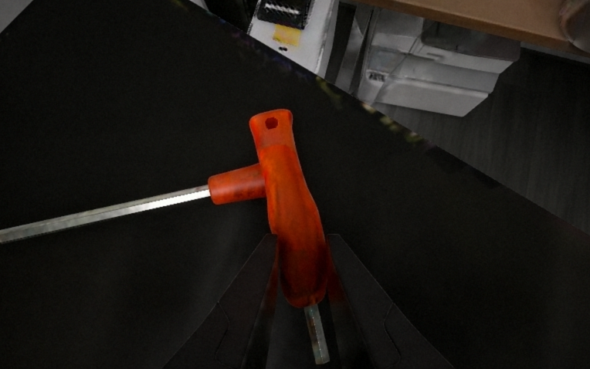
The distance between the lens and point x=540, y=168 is 45 inches.
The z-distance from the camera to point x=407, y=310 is 5 inches.
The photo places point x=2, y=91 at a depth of 6 inches.
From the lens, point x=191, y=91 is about 6 inches away.
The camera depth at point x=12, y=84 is 6 inches.
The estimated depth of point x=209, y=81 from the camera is 6 inches.
